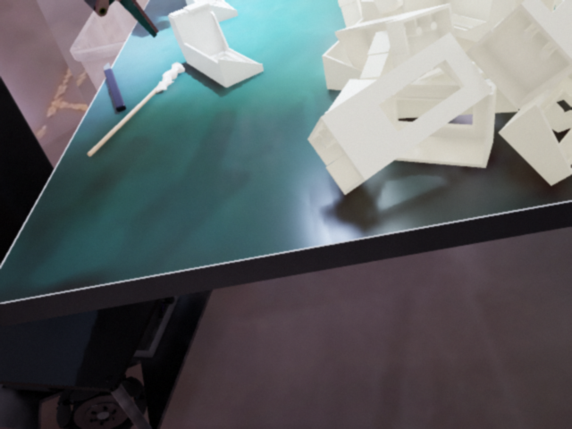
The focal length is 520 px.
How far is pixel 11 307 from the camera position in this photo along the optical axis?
356 mm

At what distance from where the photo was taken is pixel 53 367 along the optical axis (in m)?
0.88

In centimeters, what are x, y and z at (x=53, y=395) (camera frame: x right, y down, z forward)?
(-46.4, 36.1, 104.6)

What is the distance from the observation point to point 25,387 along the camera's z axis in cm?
106.1

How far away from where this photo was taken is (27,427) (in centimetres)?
99.8

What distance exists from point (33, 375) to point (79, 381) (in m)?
0.09

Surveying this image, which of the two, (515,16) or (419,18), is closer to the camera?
(515,16)

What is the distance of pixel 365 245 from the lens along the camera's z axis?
1.106ft

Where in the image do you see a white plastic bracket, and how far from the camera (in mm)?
(532, 37), 309 mm

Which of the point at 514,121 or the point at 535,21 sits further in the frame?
the point at 514,121

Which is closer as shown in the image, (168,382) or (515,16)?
(515,16)

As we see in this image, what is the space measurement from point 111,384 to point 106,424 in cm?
30.5

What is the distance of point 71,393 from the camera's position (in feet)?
3.34

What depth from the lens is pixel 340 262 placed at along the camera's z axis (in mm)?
345

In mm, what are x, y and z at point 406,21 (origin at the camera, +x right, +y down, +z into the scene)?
(85, -137, 370)

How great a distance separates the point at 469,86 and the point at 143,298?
0.839 ft

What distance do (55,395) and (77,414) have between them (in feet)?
0.20

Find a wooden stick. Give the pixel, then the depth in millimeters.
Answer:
(174,72), 583 millimeters

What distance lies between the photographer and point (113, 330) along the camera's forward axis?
3.002 ft
